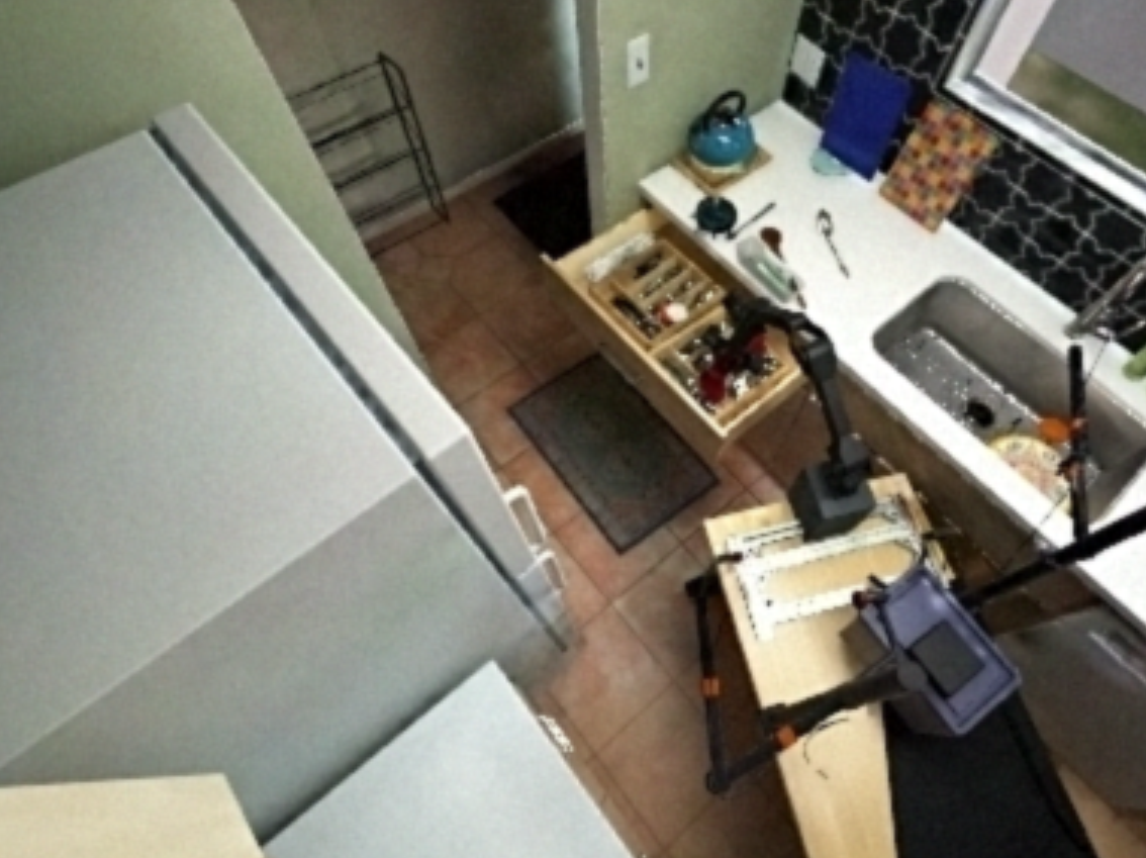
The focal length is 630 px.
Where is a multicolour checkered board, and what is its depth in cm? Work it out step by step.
Location: (920, 162)
Edges: (905, 145), (966, 186)
Size in the image = √((966 - 905)² + (186 - 145)²) = 73 px
True size ≈ 21.9 cm
Distance = focal length × true size / size in the image = 630 × 21.9 / 73 = 189.0 cm
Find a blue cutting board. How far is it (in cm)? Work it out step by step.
Location: (859, 95)
Edges: (840, 163), (882, 70)
Size in the image = √((882 - 840)² + (163 - 70)²) = 102 px
True size ≈ 30.2 cm
Distance = focal length × true size / size in the image = 630 × 30.2 / 102 = 186.5 cm
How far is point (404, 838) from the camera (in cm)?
116.9
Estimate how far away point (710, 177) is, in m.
1.97
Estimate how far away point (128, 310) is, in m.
0.78
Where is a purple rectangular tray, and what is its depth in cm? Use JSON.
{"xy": [923, 589], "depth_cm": 138.5}
